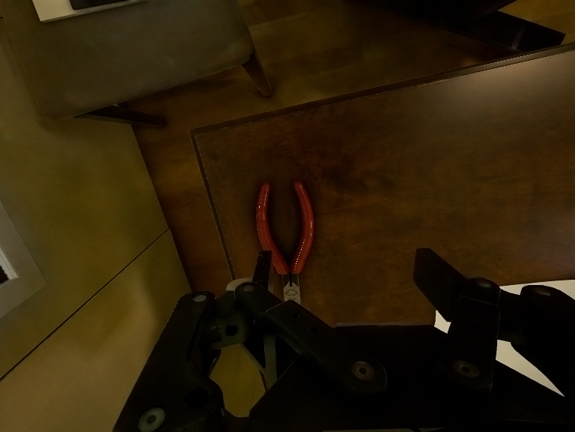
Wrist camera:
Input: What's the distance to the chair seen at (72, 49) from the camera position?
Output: It's about 490 millimetres away.
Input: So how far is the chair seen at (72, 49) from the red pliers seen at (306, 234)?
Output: That's roughly 552 millimetres.
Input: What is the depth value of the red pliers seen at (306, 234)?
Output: Estimated at 241 millimetres.
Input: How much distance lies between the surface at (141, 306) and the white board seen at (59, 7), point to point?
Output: roughly 721 millimetres
